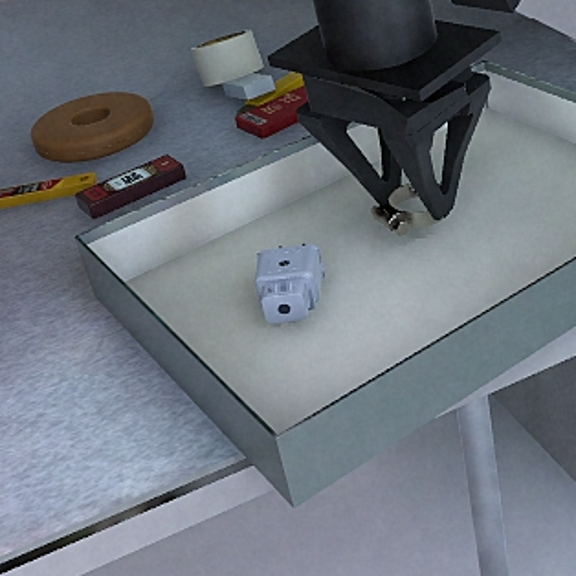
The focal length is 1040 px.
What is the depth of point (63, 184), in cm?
68.2
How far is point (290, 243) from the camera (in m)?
0.595
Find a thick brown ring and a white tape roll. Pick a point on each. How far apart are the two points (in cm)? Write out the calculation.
Thick brown ring: at (63, 125), depth ≈ 74.1 cm
White tape roll: at (241, 59), depth ≈ 78.6 cm
Gap in the image plane ≈ 12.9 cm
Depth gap = 78.6 - 74.1 = 4.5 cm
Distance = √(gap in the image plane² + depth gap²) = √(12.9² + 4.5²) = 13.7 cm
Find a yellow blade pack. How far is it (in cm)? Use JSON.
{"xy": [54, 189], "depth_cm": 67.8}
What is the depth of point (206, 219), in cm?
60.1
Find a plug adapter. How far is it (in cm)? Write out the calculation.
Position in the image: (277, 274)
Opposite edges: (255, 286), (320, 281)
Size in the image = √((320 - 255)² + (286 - 281)²) = 65 px
Physical size ≈ 3.3 cm
Distance from the camera = focal length × physical size / size in the image = 1040 × 3.3 / 65 = 52.8 cm
